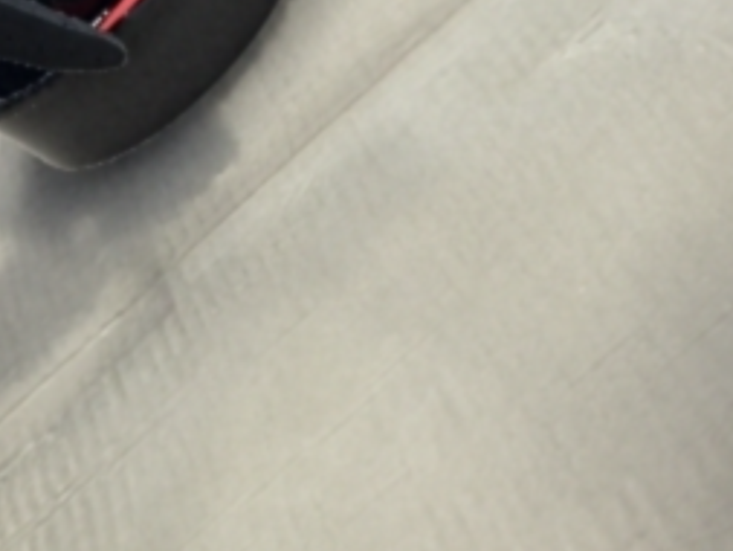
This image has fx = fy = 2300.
[INFO] the surface at column 482, row 195/the surface at column 354, row 73 farther from lens: The surface at column 354, row 73.
[INFO] the surface at column 412, row 294 or the surface at column 693, row 503 farther away: The surface at column 412, row 294.
[INFO] the surface at column 618, row 126 camera range: 56.5 cm.
[INFO] Distance (the surface at column 354, row 73, the surface at column 656, row 239): 17.7 cm.
[INFO] the surface at column 204, row 305 depth value: 64.9 cm.
[INFO] the surface at column 656, row 239 z distance from camera: 52.5 cm.
[INFO] the surface at column 204, row 305 to the surface at column 618, row 126 straight line: 14.4 cm.
